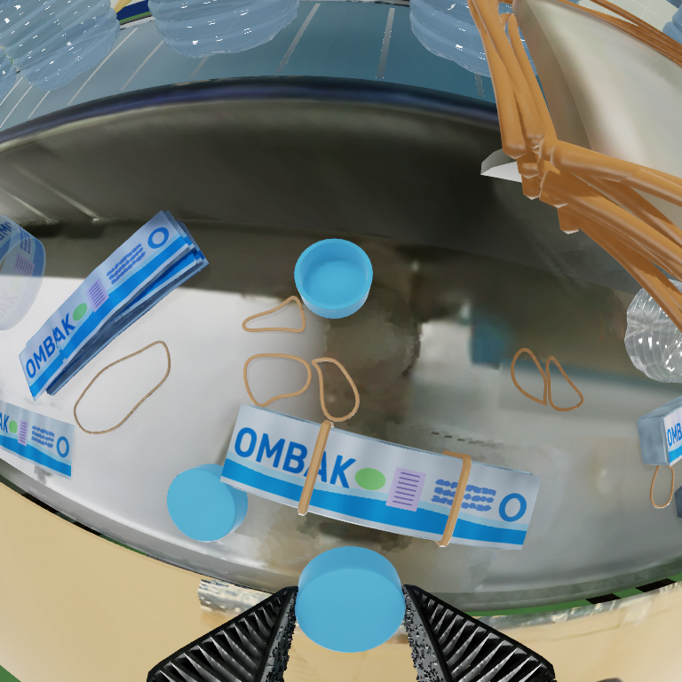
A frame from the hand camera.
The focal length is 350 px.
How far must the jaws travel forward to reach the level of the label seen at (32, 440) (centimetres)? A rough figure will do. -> 6 centimetres.
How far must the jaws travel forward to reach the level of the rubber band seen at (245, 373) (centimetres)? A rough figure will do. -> 8 centimetres.
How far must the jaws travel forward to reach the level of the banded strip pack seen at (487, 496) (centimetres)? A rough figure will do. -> 2 centimetres.
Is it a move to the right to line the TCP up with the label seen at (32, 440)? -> No.
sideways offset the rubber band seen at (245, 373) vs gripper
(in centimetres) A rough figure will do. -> 5 centimetres left.
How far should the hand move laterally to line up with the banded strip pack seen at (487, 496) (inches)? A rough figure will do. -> 2 inches right.
